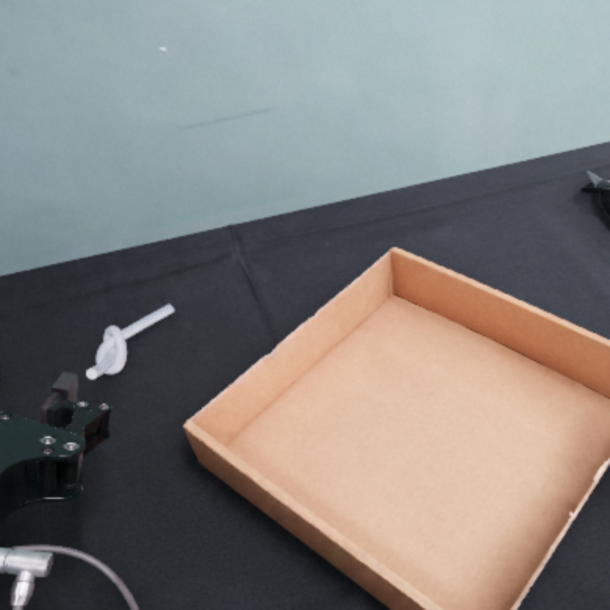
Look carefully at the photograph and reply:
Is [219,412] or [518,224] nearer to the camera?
[219,412]

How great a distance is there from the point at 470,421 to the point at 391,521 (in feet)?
0.28

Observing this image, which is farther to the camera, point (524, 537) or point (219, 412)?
point (219, 412)

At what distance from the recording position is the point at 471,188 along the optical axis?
1.856ft

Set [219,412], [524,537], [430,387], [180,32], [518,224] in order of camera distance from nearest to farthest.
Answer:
[524,537], [219,412], [430,387], [518,224], [180,32]

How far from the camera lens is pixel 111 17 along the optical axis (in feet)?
2.35

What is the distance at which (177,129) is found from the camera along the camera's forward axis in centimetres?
80.3

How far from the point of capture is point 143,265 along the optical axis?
525mm

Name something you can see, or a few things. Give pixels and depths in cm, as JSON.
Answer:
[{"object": "brown cardboard box", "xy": [446, 434], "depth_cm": 36.1}, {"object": "white knotted strip", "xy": [107, 365], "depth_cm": 41.4}]

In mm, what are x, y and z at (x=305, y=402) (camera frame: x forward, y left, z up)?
(393, -2, -67)

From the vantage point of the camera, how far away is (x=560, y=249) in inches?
19.13

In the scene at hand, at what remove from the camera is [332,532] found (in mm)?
280

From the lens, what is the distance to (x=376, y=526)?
32.0cm

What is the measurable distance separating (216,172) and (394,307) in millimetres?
469

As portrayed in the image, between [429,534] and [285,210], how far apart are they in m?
0.66

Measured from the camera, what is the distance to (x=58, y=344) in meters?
0.46

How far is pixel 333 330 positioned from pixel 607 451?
0.638 ft

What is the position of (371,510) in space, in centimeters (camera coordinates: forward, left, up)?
(32.8, -3.8, -11.9)
